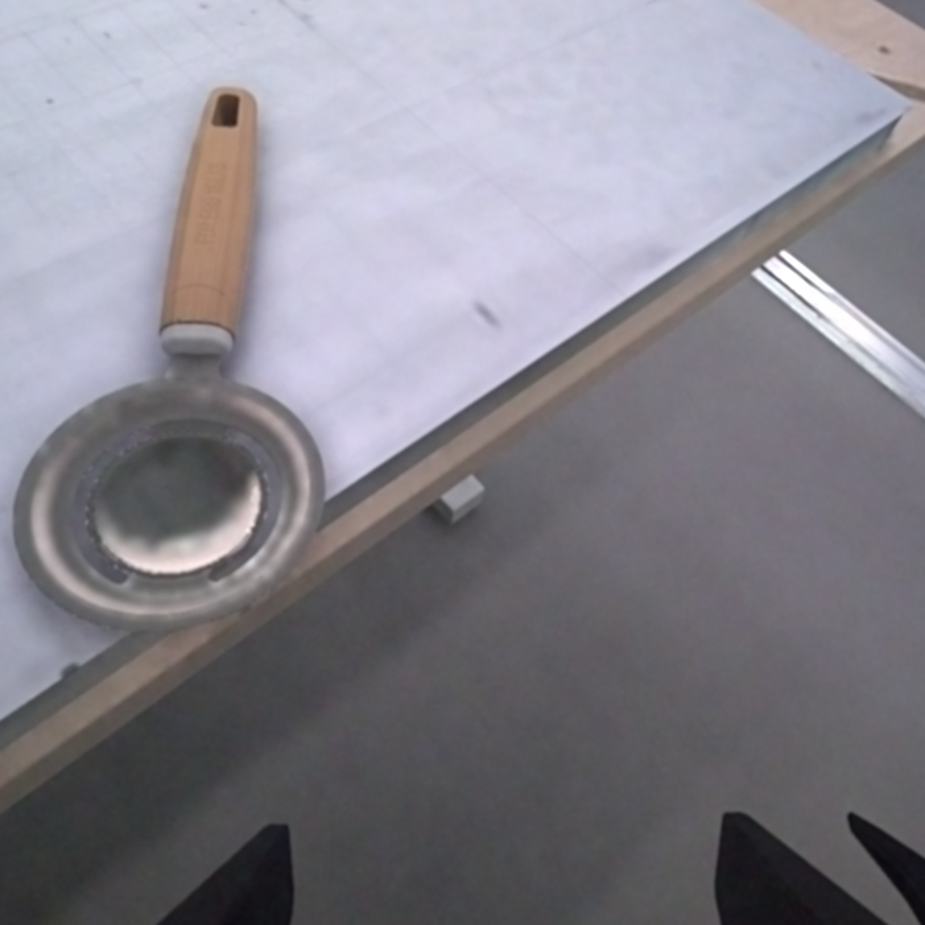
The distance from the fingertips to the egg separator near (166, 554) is 12.2 cm.
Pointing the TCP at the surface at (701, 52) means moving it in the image up.
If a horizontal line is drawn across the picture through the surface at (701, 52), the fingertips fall below it.
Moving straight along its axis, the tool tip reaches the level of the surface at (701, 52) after 29.5 cm.
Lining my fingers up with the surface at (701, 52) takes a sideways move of 9.3 cm to the right.
